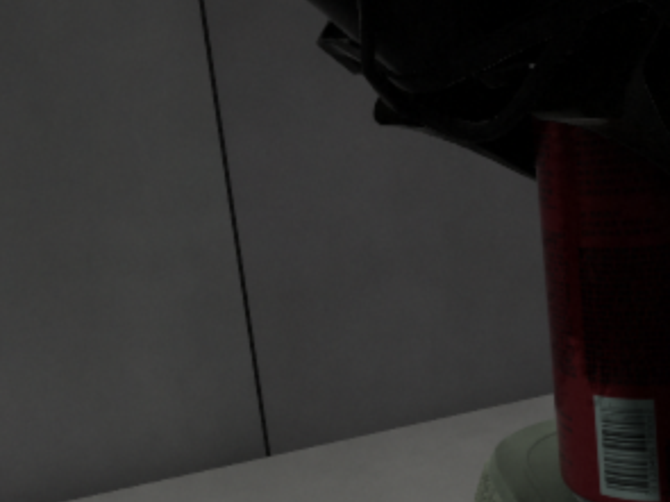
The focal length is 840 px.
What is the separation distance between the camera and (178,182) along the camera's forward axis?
1.743 ft

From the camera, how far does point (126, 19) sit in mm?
504

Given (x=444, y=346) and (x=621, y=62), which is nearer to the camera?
(x=621, y=62)

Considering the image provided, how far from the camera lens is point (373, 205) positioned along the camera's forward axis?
1.844 ft

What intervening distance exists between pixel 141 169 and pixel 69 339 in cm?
12.0

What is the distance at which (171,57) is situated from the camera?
0.514 m

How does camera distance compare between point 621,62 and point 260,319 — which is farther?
point 260,319

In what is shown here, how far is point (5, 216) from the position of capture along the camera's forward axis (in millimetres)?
514

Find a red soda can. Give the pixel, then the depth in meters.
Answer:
[634, 219], 0.245 meters

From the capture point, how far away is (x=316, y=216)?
0.555 meters

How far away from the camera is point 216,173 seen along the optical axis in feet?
1.756

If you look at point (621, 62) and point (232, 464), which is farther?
point (232, 464)

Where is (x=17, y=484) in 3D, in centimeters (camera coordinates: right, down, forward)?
(-20.9, 15.4, 55.2)

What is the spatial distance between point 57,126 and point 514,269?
0.321 meters

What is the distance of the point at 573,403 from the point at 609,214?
2.53 inches

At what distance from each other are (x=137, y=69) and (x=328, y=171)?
136 millimetres

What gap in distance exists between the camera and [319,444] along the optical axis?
59.2 cm

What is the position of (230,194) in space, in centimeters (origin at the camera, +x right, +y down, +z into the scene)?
(-6.8, -3.7, 54.1)
